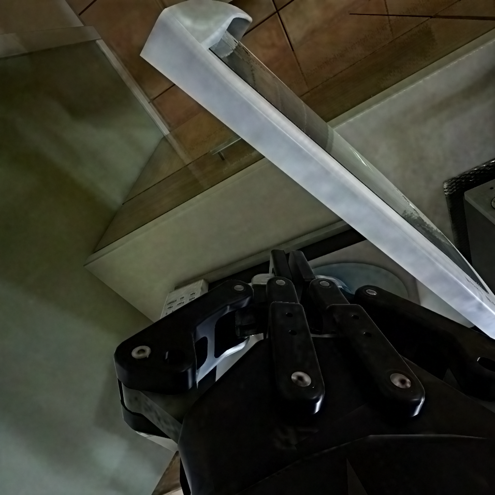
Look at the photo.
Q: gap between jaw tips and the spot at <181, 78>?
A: 11.5 centimetres
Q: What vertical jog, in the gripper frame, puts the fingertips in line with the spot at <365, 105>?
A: 10.6 centimetres up
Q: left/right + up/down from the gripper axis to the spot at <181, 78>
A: 5.5 centimetres left, then 9.9 centimetres up
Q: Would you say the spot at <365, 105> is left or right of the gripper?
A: right
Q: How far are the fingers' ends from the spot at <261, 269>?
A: 42.9 centimetres
